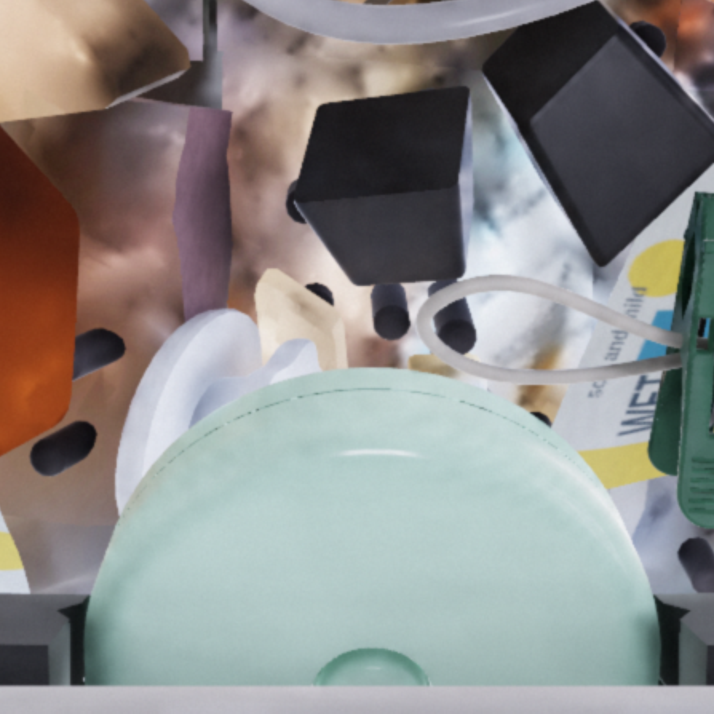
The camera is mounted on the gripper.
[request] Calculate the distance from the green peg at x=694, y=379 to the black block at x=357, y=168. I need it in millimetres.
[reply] I get 63 millimetres.
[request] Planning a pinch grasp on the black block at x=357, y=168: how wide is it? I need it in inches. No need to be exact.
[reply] Maybe 1 inch.
